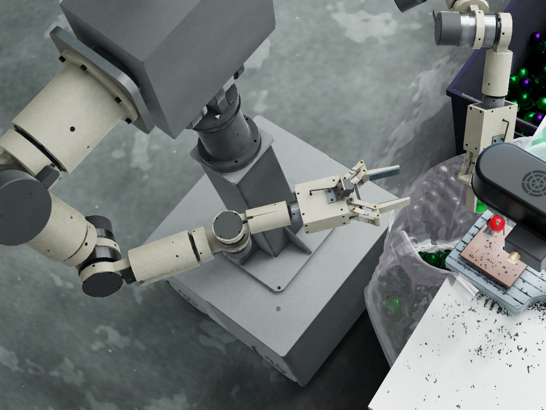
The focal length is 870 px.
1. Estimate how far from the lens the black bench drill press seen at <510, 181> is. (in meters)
1.34 meters
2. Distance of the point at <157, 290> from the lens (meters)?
2.56 meters
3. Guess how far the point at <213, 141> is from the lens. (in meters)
1.77 meters
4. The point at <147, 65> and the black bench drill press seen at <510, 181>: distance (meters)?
0.58 meters
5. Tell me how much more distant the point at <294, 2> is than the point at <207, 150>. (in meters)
1.13 meters
